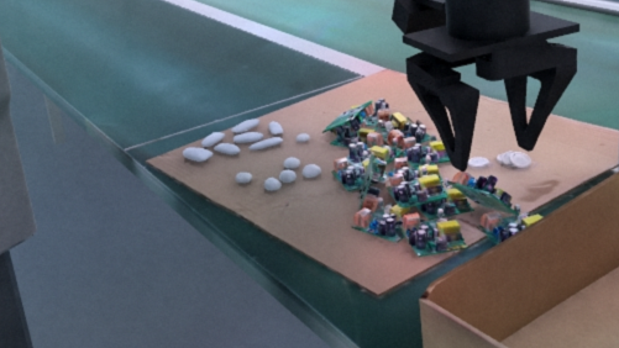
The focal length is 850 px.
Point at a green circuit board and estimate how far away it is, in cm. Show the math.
Location: (445, 231)
Opposite edges: (405, 236), (460, 227)
Apparent size = sqrt((460 - 405)^2 + (236 - 227)^2) = 56 px
Physical size: about 4.6 cm
Depth = focal length * physical size / apparent size = 850 * 4.6 / 56 = 69.8 cm
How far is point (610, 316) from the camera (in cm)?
59.6
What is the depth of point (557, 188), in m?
0.774
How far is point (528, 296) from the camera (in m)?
0.598
